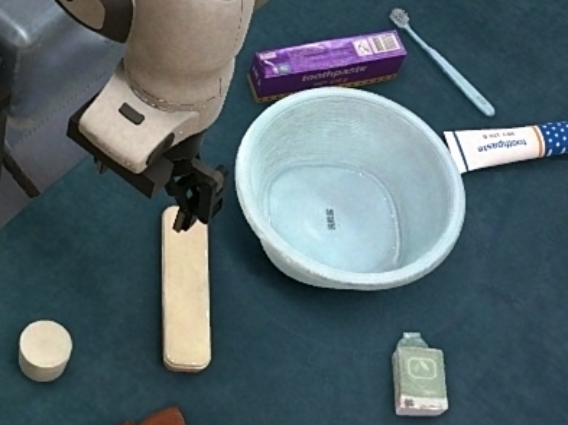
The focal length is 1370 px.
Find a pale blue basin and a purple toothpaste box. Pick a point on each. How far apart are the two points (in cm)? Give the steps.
Pale blue basin: pixel (346, 226), depth ≈ 157.8 cm
Purple toothpaste box: pixel (362, 68), depth ≈ 165.2 cm
Offset in the image plane ≈ 19.5 cm
Depth offset = 165.2 - 157.8 = 7.4 cm
Straight-line distance = sqrt(offset in the image plane^2 + depth offset^2) = sqrt(19.5^2 + 7.4^2) = 20.9 cm
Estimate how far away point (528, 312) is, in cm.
155.8
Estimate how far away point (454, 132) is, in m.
1.657
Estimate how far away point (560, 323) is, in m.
1.557
